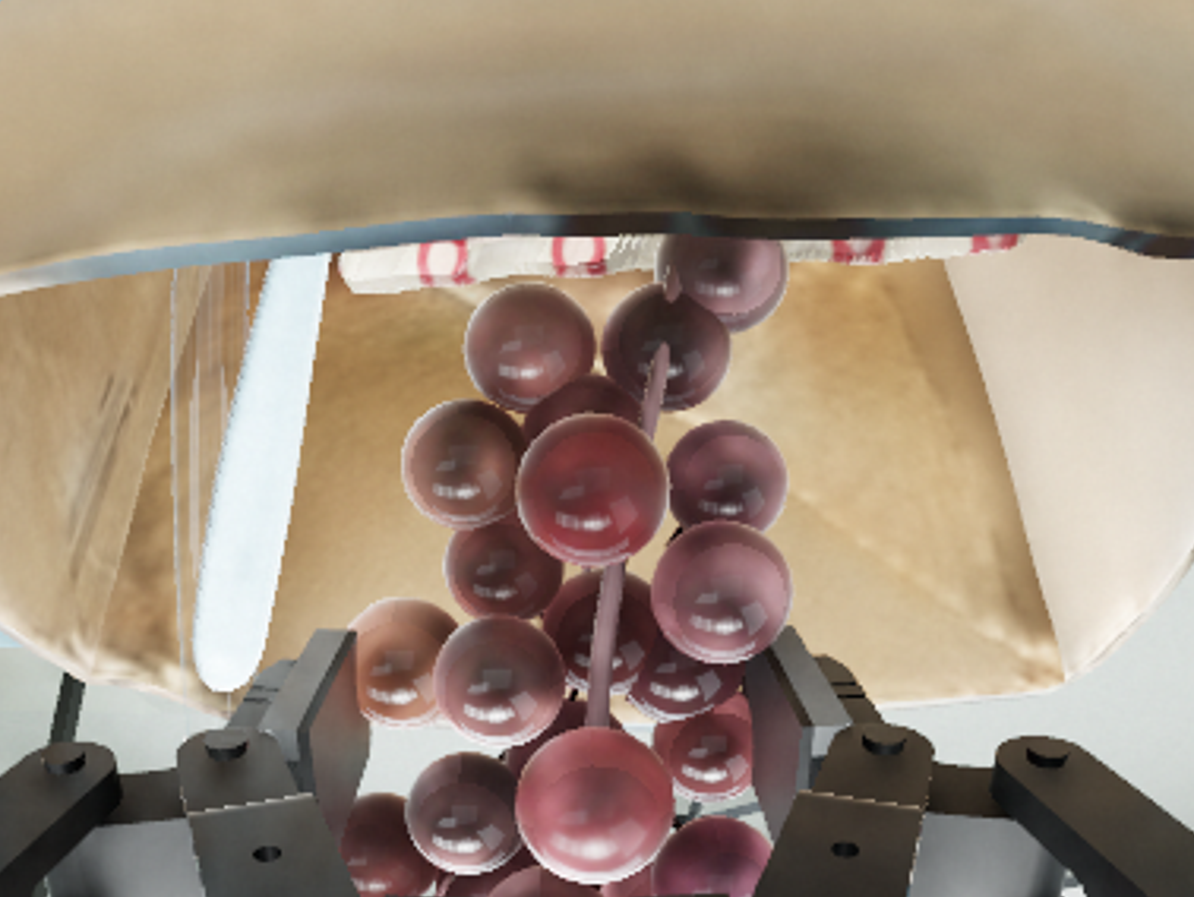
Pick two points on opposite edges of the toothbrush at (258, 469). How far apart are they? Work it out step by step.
Actual span ≈ 1.6 cm
Opposite edges: (218, 462), (296, 476)
Span in the image = √((296 - 218)² + (476 - 462)²) = 79 px
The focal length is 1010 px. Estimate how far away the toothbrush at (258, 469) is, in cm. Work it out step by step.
Depth = focal length × actual span / span in the image = 1010 × 1.6 / 79 = 20.5 cm
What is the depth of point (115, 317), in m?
0.227
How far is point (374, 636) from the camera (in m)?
0.143
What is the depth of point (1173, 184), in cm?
10.8
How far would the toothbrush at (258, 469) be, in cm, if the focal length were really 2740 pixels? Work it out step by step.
Depth = focal length × actual span / span in the image = 2740 × 1.6 / 79 = 55.5 cm
